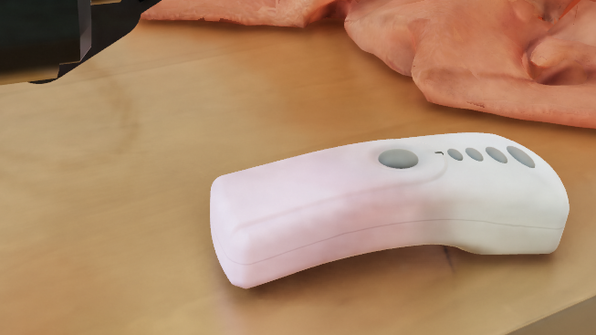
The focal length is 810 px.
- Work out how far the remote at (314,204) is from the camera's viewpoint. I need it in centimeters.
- 27.4 centimetres.
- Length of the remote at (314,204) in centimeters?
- 13.1 centimetres.
